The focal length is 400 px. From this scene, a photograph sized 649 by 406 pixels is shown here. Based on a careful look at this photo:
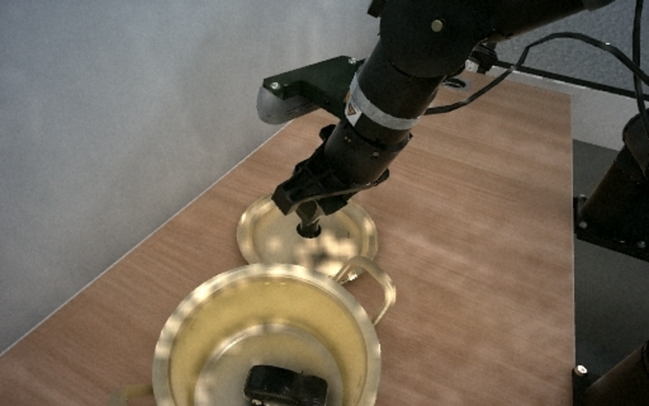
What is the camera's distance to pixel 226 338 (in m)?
0.360

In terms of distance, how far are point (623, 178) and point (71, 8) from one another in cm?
59.7

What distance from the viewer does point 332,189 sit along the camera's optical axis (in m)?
0.331

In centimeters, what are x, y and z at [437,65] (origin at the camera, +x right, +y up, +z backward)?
(6.8, 8.2, -23.8)

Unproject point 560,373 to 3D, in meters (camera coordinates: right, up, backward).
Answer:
(0.219, -0.158, -0.370)

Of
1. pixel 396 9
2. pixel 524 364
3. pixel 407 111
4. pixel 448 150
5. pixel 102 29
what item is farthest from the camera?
pixel 448 150

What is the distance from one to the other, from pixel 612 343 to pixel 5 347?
151.3 centimetres

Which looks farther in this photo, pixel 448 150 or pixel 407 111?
pixel 448 150

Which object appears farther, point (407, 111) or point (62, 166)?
point (62, 166)

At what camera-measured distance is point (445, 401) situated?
34.0 cm

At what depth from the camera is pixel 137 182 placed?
0.407 metres

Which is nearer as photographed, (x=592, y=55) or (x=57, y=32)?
(x=57, y=32)

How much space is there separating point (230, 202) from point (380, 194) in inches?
7.97

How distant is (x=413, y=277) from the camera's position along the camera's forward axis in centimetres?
44.2

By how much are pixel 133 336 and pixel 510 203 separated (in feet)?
1.619

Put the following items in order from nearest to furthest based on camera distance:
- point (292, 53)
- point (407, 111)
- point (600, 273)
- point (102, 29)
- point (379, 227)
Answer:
point (407, 111), point (102, 29), point (379, 227), point (292, 53), point (600, 273)

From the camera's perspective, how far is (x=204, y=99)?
1.495 feet

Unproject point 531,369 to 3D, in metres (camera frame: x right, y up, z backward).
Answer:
(0.192, -0.155, -0.370)

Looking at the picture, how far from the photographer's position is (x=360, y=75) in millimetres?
288

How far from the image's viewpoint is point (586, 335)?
1.267 m

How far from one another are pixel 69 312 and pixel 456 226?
43.8cm

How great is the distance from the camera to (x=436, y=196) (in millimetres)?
559

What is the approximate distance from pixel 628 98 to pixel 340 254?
806 mm
